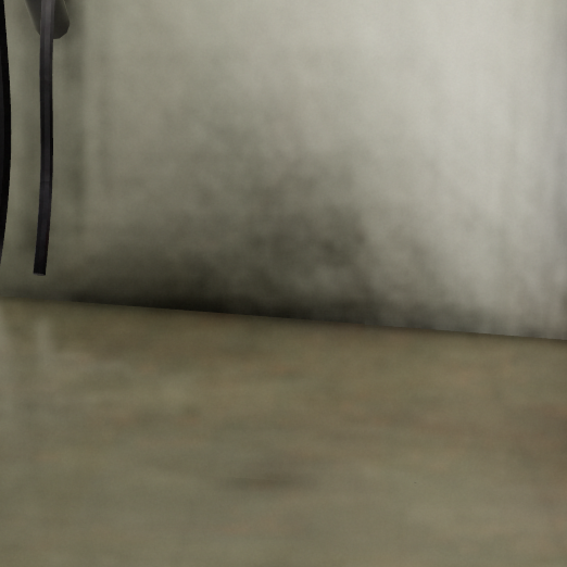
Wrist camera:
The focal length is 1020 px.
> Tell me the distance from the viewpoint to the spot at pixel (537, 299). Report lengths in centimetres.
42.8 cm.
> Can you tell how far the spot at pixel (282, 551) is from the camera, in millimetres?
230 mm.
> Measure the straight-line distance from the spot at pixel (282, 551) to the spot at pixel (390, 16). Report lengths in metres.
0.245 m.
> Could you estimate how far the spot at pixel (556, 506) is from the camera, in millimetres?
263 mm.
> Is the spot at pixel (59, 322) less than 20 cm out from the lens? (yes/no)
No.
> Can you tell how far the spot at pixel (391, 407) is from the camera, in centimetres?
33.2 cm.
